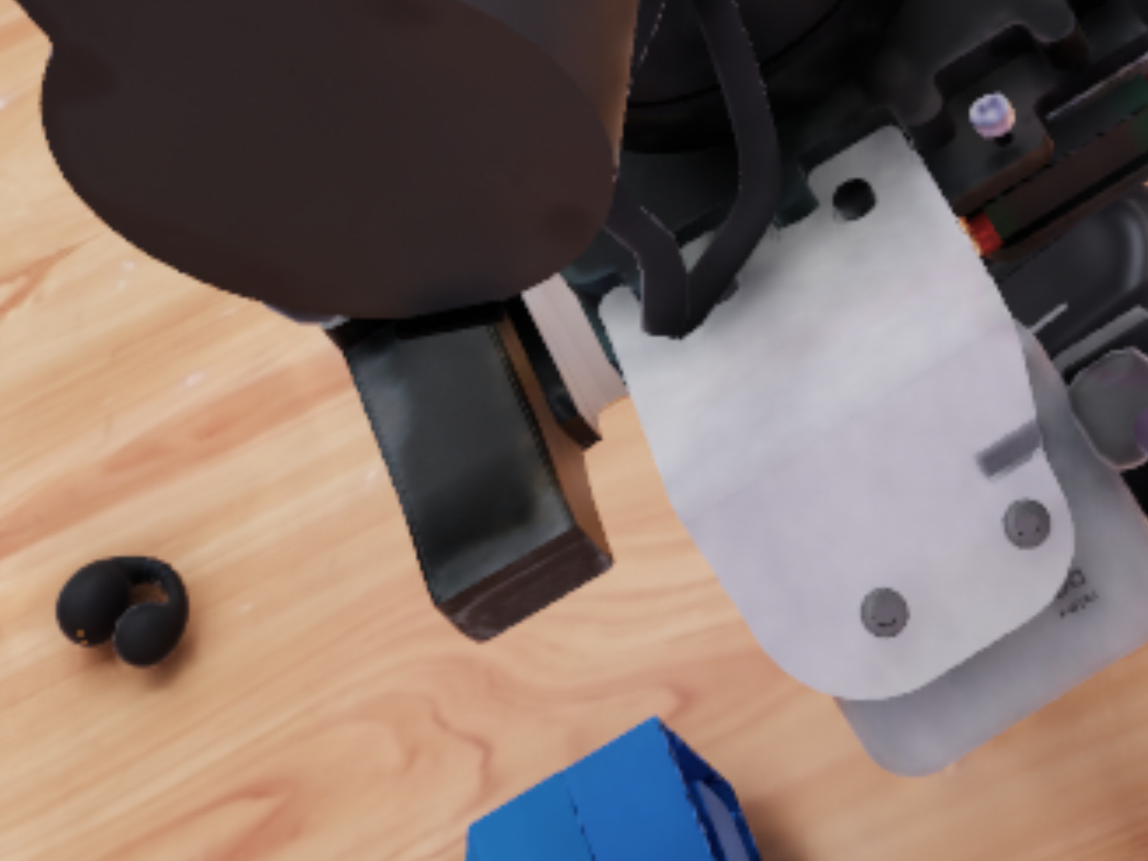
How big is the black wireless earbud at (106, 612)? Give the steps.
Actual span ≈ 2.6 cm
Edge pixels: (56, 612), (189, 612)
Span in pixels = 189 - 56 = 133 px
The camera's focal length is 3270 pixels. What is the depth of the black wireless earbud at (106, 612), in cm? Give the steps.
Distance from the camera = focal length * actual span / span in pixels = 3270 * 2.6 / 133 = 63.9 cm
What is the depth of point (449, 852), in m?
0.605
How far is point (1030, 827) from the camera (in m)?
0.565
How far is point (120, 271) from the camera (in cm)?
71.9
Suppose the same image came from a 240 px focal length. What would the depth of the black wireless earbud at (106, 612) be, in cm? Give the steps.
Distance from the camera = focal length * actual span / span in pixels = 240 * 2.6 / 133 = 4.7 cm
